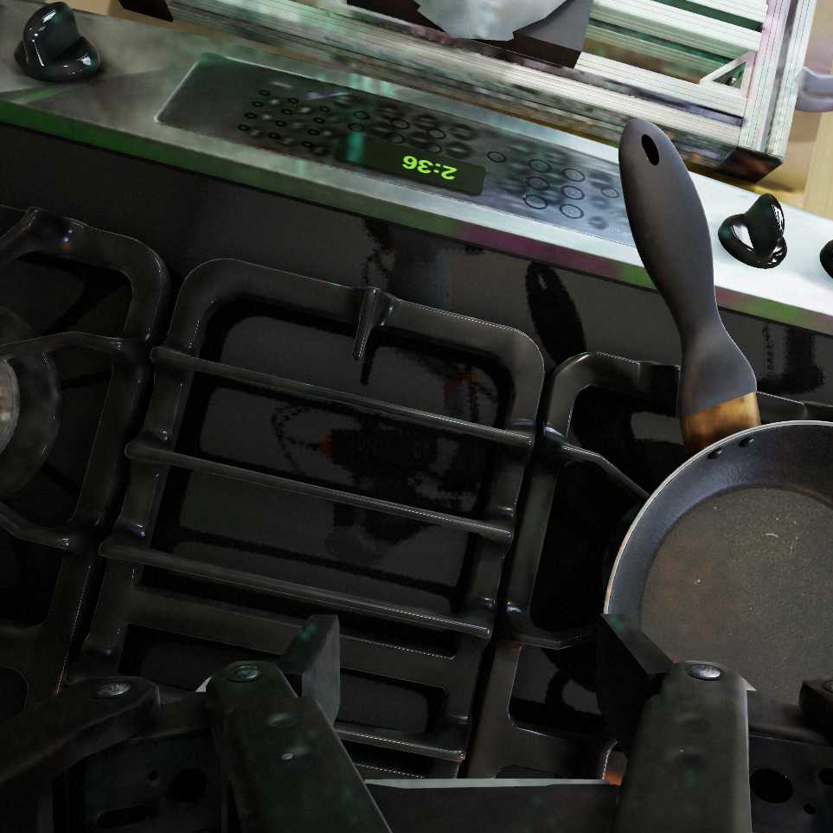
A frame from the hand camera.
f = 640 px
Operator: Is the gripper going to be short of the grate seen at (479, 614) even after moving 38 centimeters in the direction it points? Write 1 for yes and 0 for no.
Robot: 0
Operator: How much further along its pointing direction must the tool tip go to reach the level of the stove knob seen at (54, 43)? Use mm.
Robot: That'd be 232 millimeters.
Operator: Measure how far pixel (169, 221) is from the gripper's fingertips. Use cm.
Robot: Estimated at 33.4 centimeters.
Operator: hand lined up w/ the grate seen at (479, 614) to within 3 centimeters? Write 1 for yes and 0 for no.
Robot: 0
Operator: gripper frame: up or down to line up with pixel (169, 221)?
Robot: In the tool frame, pointing straight at pixel (169, 221) requires the gripper to move up.
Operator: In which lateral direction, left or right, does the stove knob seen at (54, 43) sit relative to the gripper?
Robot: Left, that's it.
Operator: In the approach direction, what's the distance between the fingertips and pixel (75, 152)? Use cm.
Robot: About 22.7 centimeters along the axis.
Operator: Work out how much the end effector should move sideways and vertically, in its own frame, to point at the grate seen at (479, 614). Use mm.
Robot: It's 14 millimeters to the right and 47 millimeters down.
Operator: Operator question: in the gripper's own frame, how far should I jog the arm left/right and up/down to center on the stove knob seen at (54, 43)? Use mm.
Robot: The sideways and vertical offset from the gripper's axis to the stove knob seen at (54, 43) is 237 millimeters to the left and 282 millimeters up.
